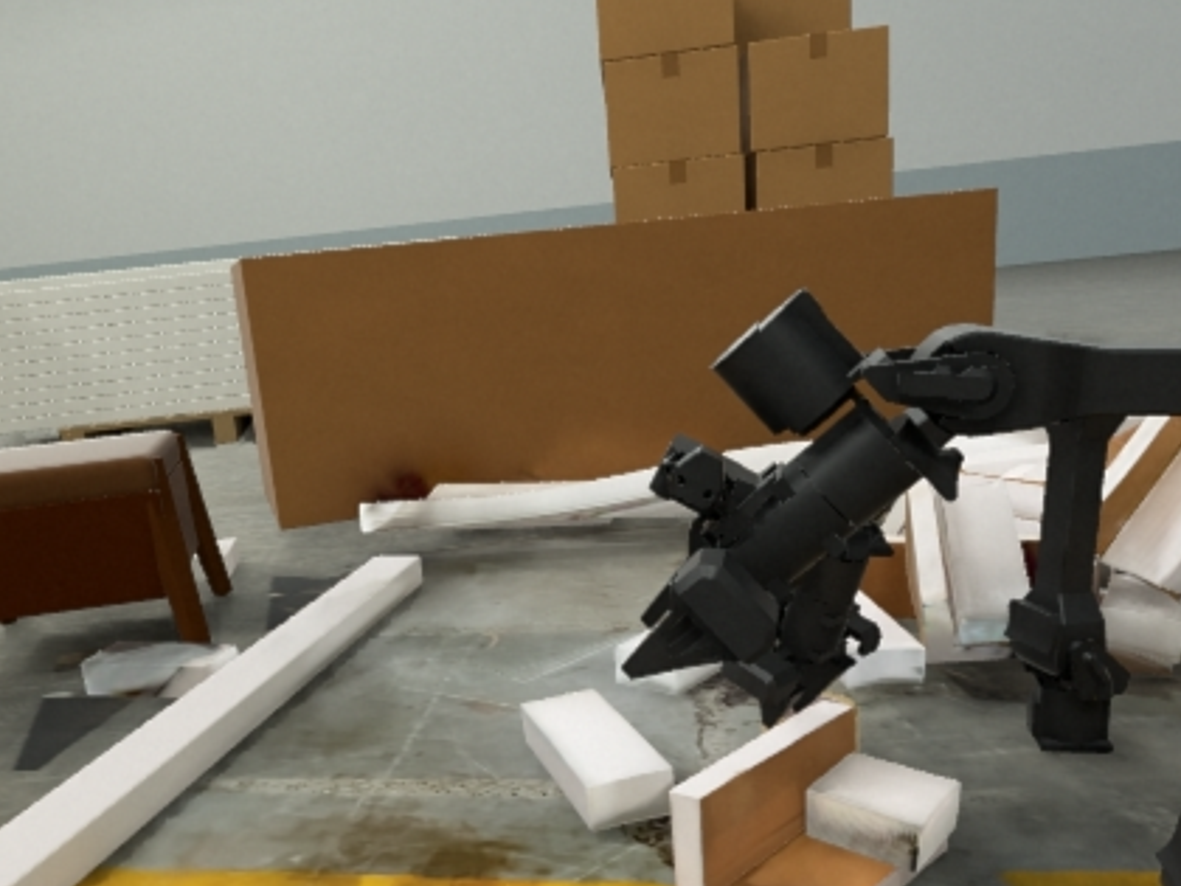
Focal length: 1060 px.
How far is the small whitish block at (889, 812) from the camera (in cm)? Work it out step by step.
Actual span ≈ 12.1 cm
Opposite edges: (807, 789), (952, 831)
Apparent span = √((952 - 807)² + (831 - 789)²) = 151 px
Depth = focal length × actual span / apparent span = 1060 × 12.1 / 151 = 84.9 cm
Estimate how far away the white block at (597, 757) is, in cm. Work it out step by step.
Actual span ≈ 9.8 cm
Opposite edges: (560, 786), (635, 729)
Apparent span = √((635 - 560)² + (786 - 729)²) = 94 px
Depth = focal length × actual span / apparent span = 1060 × 9.8 / 94 = 110.5 cm
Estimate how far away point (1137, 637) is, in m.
1.202
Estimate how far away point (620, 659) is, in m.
1.331
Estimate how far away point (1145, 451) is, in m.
1.199
